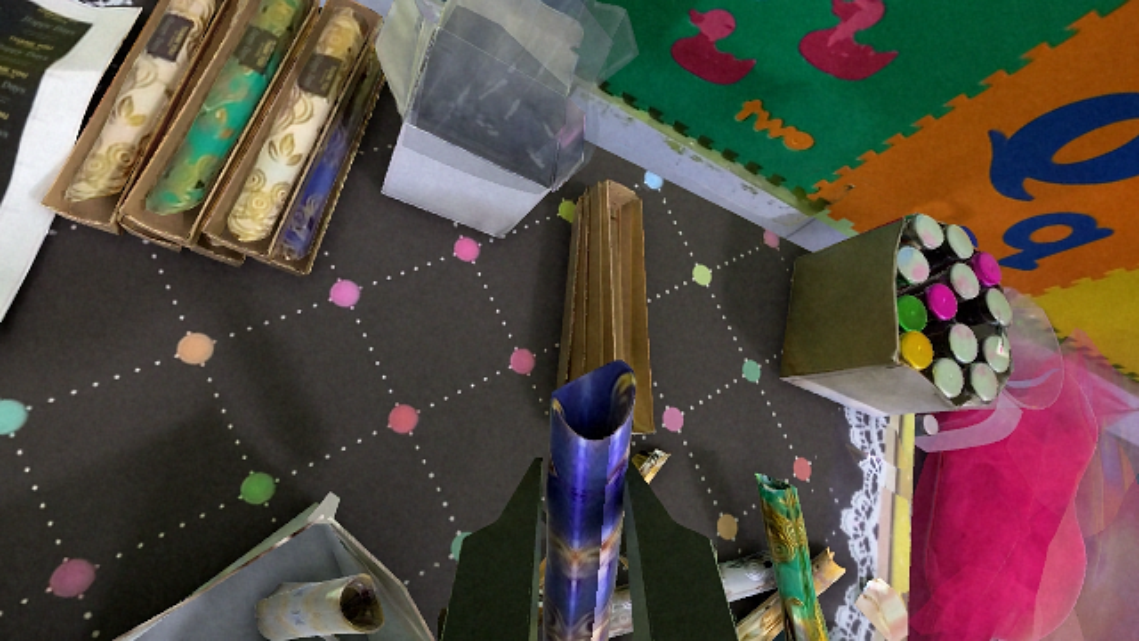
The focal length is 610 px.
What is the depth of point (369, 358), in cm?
29.7
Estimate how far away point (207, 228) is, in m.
0.254
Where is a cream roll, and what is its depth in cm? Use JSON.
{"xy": [173, 47], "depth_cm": 27.8}
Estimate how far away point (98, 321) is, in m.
0.258
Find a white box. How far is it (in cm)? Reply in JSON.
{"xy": [483, 196], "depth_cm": 29.8}
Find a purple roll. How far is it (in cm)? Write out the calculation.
Position in the image: (589, 503)
Endpoints: (546, 498), (622, 502)
Size in pixels = √((622 − 546)² + (502 − 498)²) = 76 px
Actual size ≈ 1.7 cm
Depth = focal length × actual size / size in pixels = 610 × 1.7 / 76 = 13.6 cm
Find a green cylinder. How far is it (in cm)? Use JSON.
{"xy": [264, 61], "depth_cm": 27.8}
